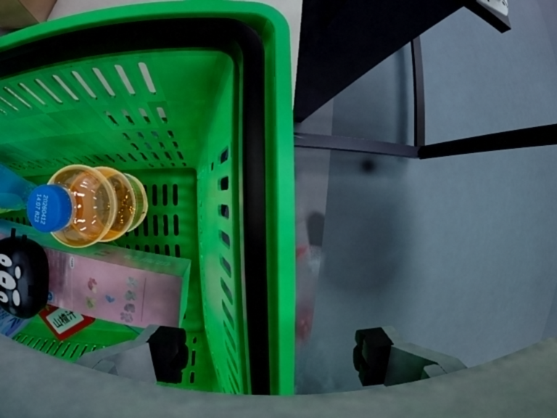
what's the side-to-side gap from the fingers to the drink bottle near (x=101, y=194)
Measure in mm. Number only. Positive means right.
-113
Is my hand nearer to point (x=47, y=126) or to point (x=400, y=17)?
point (x=47, y=126)
For pointing straight at the drink bottle near (x=101, y=194), is the needed shift up or down in the camera frame?
up
